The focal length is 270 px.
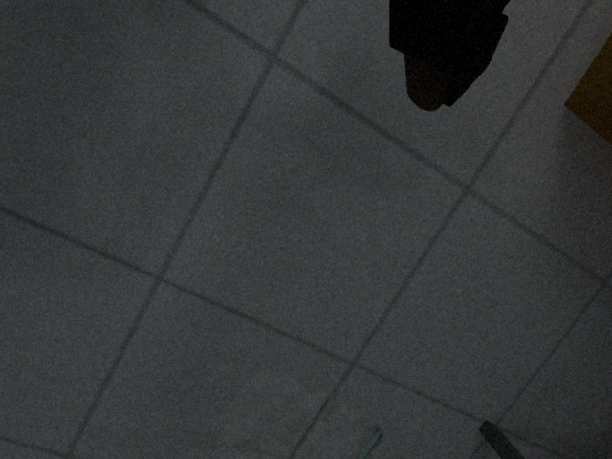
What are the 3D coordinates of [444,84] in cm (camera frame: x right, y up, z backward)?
(4.7, 4.9, -9.3)

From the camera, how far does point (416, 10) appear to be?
75 millimetres

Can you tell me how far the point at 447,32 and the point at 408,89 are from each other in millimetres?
39

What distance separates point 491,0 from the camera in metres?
0.07

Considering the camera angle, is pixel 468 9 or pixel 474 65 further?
pixel 474 65

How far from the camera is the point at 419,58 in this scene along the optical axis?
0.08 meters

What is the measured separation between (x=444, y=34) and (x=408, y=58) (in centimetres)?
2.6

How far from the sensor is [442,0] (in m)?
0.06

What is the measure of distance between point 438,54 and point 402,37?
0.01 metres

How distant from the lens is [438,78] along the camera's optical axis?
0.09 metres

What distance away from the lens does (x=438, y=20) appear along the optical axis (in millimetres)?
68

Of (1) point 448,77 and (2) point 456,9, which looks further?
(1) point 448,77

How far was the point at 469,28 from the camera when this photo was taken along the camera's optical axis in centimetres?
7.3

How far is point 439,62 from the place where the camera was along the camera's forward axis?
7.9 centimetres

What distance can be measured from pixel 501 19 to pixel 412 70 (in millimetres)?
27

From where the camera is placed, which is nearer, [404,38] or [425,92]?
[404,38]

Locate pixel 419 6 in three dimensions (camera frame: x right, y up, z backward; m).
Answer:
(0.030, 0.059, -0.073)

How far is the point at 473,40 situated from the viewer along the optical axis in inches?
3.28

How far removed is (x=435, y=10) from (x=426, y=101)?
0.146 feet

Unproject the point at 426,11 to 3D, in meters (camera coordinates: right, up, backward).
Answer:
(0.029, 0.053, -0.067)
